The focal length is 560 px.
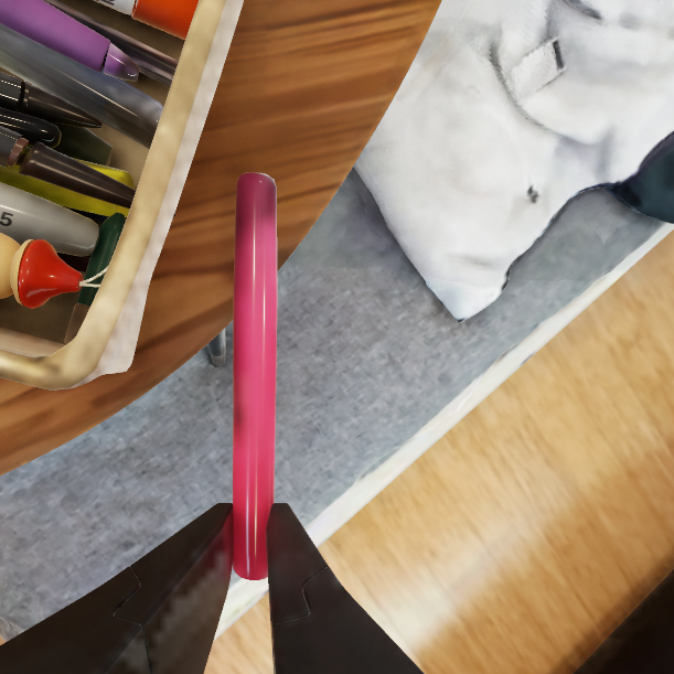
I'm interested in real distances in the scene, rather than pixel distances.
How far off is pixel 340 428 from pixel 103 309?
627 mm

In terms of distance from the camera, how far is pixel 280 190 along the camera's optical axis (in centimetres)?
21.1

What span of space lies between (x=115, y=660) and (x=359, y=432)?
0.651m

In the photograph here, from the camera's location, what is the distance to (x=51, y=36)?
0.508 feet

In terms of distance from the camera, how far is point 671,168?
32.38 inches

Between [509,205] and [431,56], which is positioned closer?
[431,56]

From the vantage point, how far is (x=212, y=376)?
68.9cm

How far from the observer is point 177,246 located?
0.199 m

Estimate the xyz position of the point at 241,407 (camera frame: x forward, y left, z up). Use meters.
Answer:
(0.127, 0.022, -0.016)

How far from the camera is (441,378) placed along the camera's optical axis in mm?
754

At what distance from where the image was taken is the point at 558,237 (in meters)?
0.817

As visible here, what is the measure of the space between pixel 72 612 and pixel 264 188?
92mm

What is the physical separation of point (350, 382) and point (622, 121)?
1.703 ft

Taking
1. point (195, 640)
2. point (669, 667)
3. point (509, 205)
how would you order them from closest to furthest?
point (195, 640), point (509, 205), point (669, 667)

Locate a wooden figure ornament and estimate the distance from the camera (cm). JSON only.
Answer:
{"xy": [35, 261], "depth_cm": 13.0}

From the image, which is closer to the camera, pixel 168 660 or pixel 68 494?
pixel 168 660

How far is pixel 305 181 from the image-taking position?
213 millimetres

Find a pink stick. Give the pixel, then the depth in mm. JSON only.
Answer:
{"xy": [259, 225], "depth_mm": 128}

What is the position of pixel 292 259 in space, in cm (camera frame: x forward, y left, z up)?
(68.1, 5.4, 9.3)
